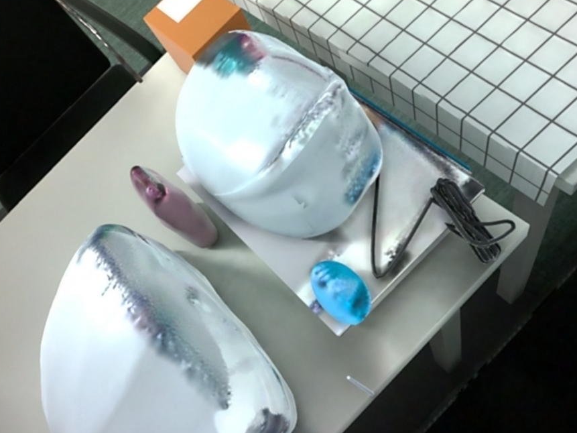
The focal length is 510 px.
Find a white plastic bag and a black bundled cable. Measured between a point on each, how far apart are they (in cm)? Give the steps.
White plastic bag: pixel (271, 159), depth ≈ 48.4 cm
Black bundled cable: pixel (485, 239), depth ≈ 48.8 cm
Difference in the image plane ≈ 21.7 cm
Depth difference = 48.8 − 48.4 = 0.4 cm
Total distance = √(difference in the image plane² + depth difference²) = √(21.7² + 0.4²) = 21.7 cm
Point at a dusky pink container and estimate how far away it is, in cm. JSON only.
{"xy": [163, 198], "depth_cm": 55.0}
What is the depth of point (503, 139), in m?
0.596
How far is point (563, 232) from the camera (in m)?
1.258
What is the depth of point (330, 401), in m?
0.557
